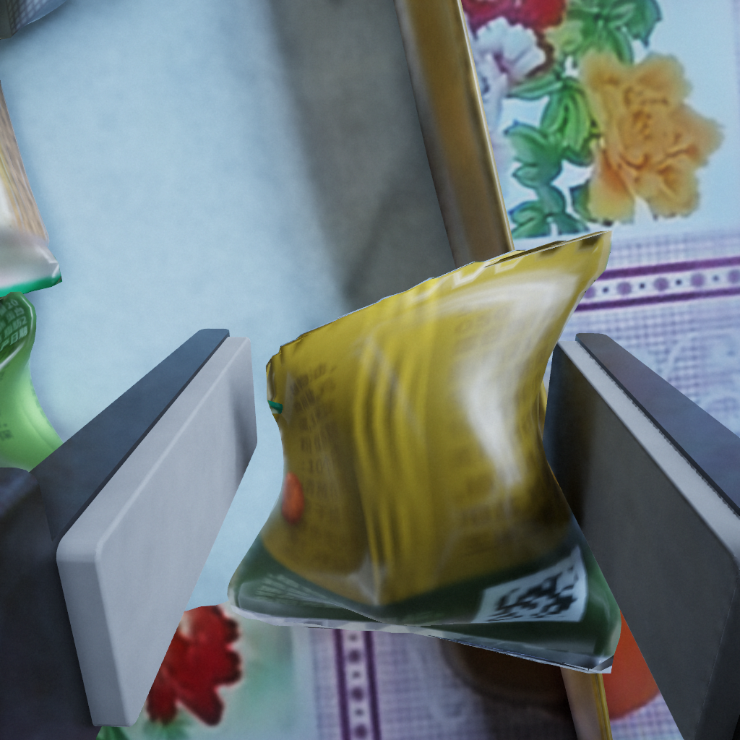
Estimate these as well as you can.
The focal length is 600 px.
Question: Work out how far the yellow snack pouch at (453, 456) is from the camera's viewpoint.
Answer: It's roughly 66 millimetres from the lens.

Question: Work out how far point (736, 371) is from the camera's viewpoint.
Answer: It's roughly 160 millimetres from the lens.

Question: Work out how far point (230, 465) is from the camera's viewpoint.
Answer: It's roughly 76 millimetres from the lens.

Question: Work out how far point (324, 401) is from the camera's viewpoint.
Answer: It's roughly 70 millimetres from the lens.

Question: Work out how far point (488, 139) is from the camera's viewpoint.
Answer: It's roughly 118 millimetres from the lens.

Question: Work out how far point (292, 433) is from the camera's viewpoint.
Answer: It's roughly 76 millimetres from the lens.

Question: I'm checking: point (717, 407) further than 320 millimetres from the camera? (Y/N)
Answer: N

